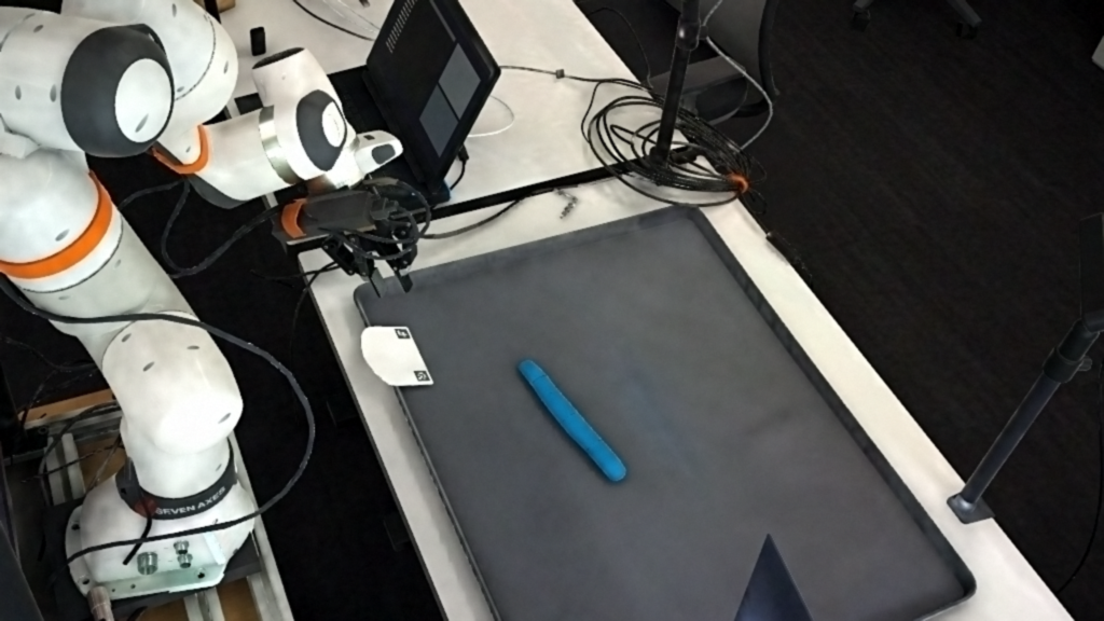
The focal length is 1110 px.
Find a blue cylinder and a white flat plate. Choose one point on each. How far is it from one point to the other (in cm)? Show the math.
Blue cylinder: pixel (609, 458), depth ≈ 155.8 cm
White flat plate: pixel (402, 368), depth ≈ 164.5 cm
Difference across the image ≈ 32.5 cm
Depth difference = 164.5 - 155.8 = 8.7 cm
Straight-line distance = √(difference across the image² + depth difference²) = √(32.5² + 8.7²) = 33.6 cm
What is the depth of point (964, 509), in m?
1.56
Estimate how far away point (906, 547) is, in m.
1.53
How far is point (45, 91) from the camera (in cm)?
87.8
